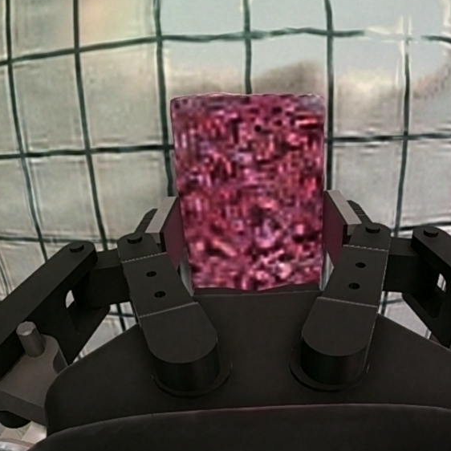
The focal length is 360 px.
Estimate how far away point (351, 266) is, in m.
0.08
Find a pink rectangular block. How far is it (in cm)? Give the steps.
Pixel: (276, 239)
Opposite edges: (178, 194), (324, 187)
Apparent span = √((324 - 178)² + (194 - 187)²) = 146 px
Real span ≈ 6.0 cm
Depth = focal length · real span / apparent span = 360 · 6.0 / 146 = 14.8 cm
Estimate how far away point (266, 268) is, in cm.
15.7
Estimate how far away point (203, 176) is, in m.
0.14
